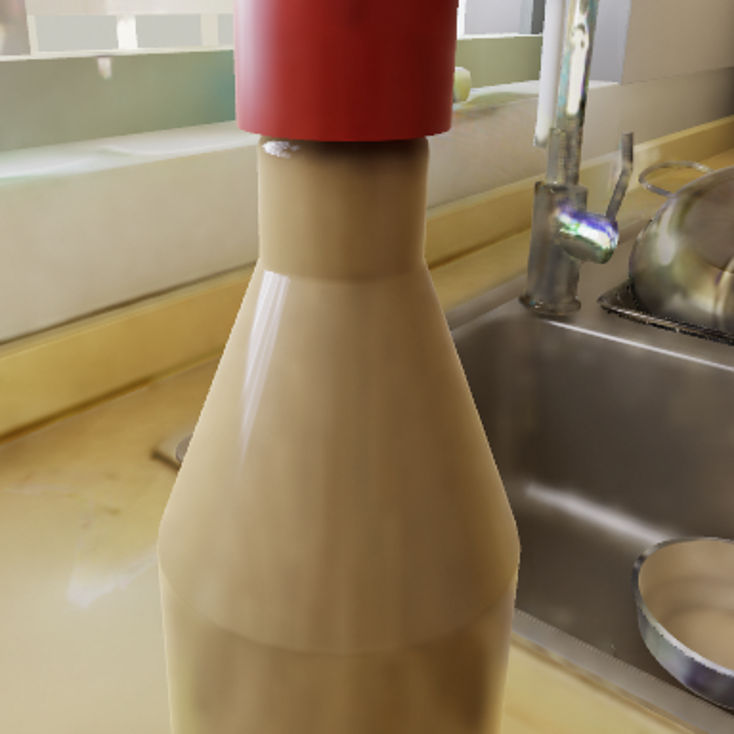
Q: The steel tap near 559,213 vs the tan bottle near 280,677, which is nearer the lens?
A: The tan bottle is closest.
Q: Depth to the spot at 348,689, please. Use cm. A rough figure will do.
A: That's 13 centimetres.
Q: How far away does the spot at 629,48 sit from the point where this was shot? Use cm. A rough figure will do.
A: About 106 centimetres.
Q: the depth at the spot at 243,453? Use cm. A rough figure will do.
A: The depth is 13 centimetres.
Q: Compute the depth of the spot at 698,446 in camera coordinates. Use cm. A rough figure will do.
A: I'd estimate 65 centimetres.
Q: What's the camera's distance to the spot at 652,427? Use cm. A rough figure will do.
A: The spot at 652,427 sits about 67 centimetres away.
Q: Which one is closer up, the spot at 488,341 or the spot at 471,505?
A: It looks like the spot at 471,505 is nearer.
